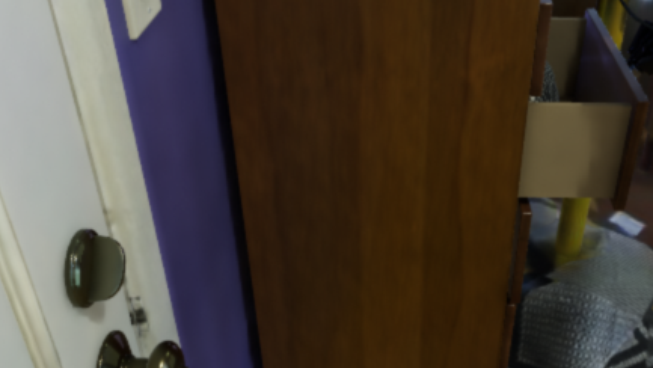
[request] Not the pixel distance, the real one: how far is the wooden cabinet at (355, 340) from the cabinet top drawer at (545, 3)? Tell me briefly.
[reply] That's roughly 23.7 inches.
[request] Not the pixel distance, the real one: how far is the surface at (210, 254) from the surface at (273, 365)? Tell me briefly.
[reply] That's roughly 12.9 inches.
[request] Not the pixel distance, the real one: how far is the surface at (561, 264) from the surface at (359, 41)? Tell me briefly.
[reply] That's roughly 54.5 inches.
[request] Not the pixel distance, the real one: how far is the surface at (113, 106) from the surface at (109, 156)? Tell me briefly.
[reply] That's roughly 1.6 inches.
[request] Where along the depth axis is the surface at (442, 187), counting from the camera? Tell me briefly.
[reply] 40.1 inches from the camera.
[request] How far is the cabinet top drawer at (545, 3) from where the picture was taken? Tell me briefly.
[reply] 34.4 inches or so.
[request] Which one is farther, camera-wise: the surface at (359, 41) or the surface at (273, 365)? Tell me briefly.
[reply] The surface at (273, 365) is deeper.
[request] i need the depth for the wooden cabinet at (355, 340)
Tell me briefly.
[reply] Around 46.9 inches.
